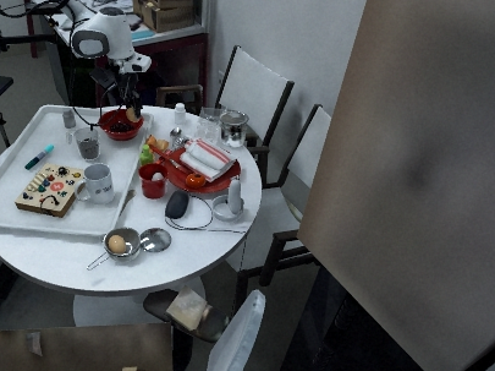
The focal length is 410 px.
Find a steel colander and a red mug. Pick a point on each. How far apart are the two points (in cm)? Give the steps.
Steel colander: at (126, 233), depth ≈ 114.9 cm
Red mug: at (148, 191), depth ≈ 126.1 cm
Offset across the image ≈ 13.3 cm
Depth offset = 126.1 - 114.9 = 11.2 cm
Distance = √(offset across the image² + depth offset²) = √(13.3² + 11.2²) = 17.4 cm
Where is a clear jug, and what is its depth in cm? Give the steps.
Location: (93, 135)
Edges: (83, 128), (83, 159)
Size in the image = 159 - 128 = 31 px
Actual size ≈ 10.5 cm
Distance = focal length × actual size / size in the image = 410 × 10.5 / 31 = 138.9 cm
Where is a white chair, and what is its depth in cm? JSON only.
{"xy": [264, 108], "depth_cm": 194.0}
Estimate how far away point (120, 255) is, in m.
1.083
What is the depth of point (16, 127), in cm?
283.2
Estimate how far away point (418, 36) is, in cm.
51.5
